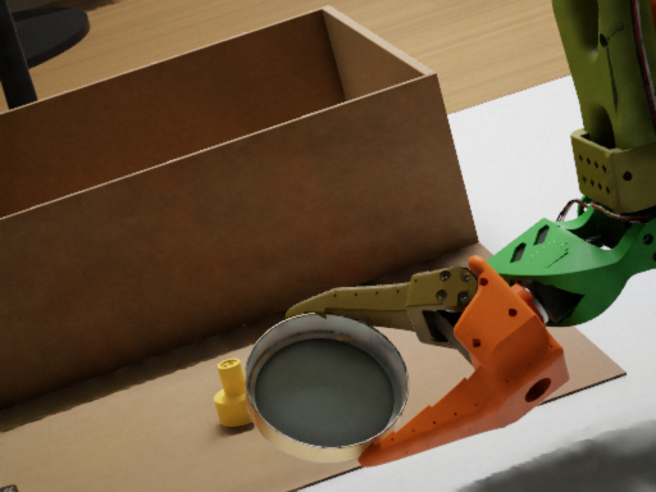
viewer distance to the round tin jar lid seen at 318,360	120 cm
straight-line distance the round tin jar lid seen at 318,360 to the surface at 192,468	12 cm
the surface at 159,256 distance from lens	143 cm
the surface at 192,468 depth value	129 cm
